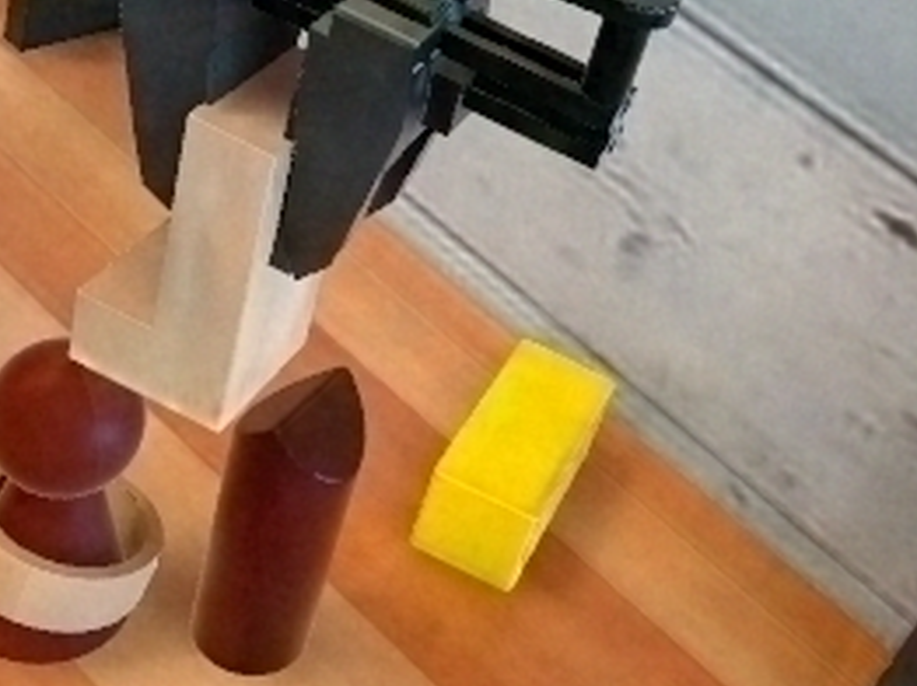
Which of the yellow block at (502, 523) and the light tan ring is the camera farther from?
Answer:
The yellow block
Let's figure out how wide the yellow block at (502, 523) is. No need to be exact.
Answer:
About 3 centimetres
